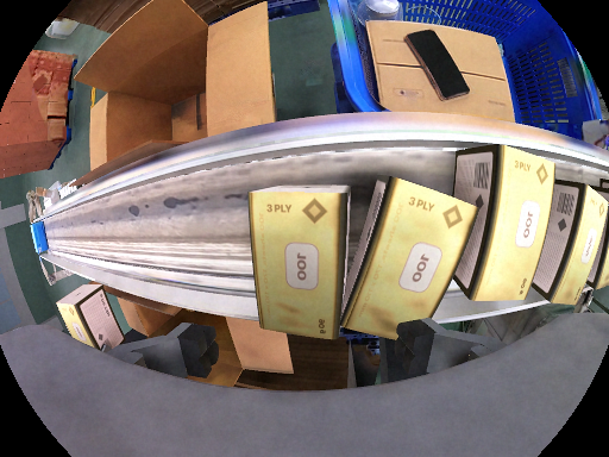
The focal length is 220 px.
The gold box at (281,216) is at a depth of 150 millimetres.
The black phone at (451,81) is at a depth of 314 millimetres.
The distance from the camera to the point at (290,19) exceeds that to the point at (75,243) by 460 millimetres.
